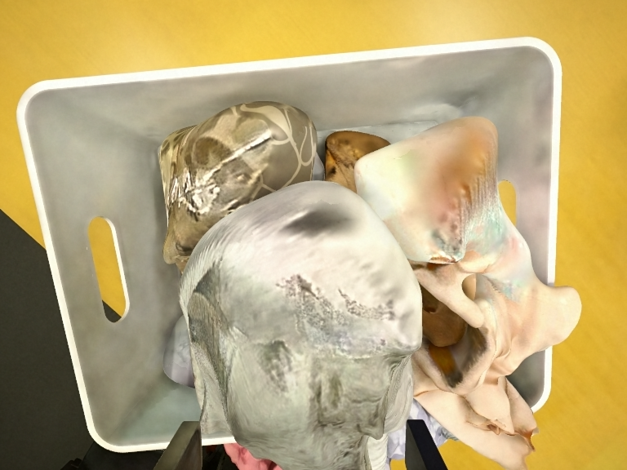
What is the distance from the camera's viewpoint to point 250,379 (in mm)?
125

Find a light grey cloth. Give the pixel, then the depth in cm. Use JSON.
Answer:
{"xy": [287, 299], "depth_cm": 12.8}

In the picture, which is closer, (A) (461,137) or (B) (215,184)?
(A) (461,137)

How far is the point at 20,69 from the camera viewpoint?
341 millimetres

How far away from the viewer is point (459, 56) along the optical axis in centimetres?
19.9

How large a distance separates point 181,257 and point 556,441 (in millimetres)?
588

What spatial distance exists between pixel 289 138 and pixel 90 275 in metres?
0.205

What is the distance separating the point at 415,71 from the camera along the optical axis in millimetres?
215

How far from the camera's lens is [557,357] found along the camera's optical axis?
402 mm

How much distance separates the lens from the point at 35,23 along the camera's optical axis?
1.097ft

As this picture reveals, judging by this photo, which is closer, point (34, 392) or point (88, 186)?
point (88, 186)

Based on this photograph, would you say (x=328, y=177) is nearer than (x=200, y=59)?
Yes

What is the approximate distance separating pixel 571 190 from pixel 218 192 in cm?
44.3

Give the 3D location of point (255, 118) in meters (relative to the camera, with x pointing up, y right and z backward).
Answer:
(0.092, -0.045, -0.220)

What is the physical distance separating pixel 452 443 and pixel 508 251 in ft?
1.241

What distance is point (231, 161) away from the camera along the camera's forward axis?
0.732 feet

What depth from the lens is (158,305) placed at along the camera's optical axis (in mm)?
328

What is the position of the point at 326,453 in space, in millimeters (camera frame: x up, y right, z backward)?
(-101, 6, -129)
